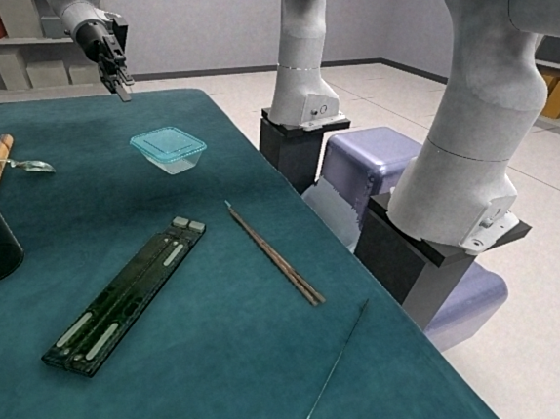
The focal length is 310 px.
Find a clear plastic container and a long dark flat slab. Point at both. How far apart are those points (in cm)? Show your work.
Clear plastic container: pixel (193, 161), depth ≈ 65.6 cm
Long dark flat slab: pixel (170, 251), depth ≈ 45.0 cm
Offset across the image ≈ 17.8 cm
Depth offset = 65.6 − 45.0 = 20.6 cm
Straight-line distance = √(offset across the image² + depth offset²) = √(17.8² + 20.6²) = 27.2 cm
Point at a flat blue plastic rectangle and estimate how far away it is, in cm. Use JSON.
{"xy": [172, 147], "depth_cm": 63.4}
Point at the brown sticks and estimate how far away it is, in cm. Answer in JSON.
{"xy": [289, 270], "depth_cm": 44.7}
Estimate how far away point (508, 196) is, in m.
0.468
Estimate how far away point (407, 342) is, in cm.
36.7
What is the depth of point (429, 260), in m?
0.478
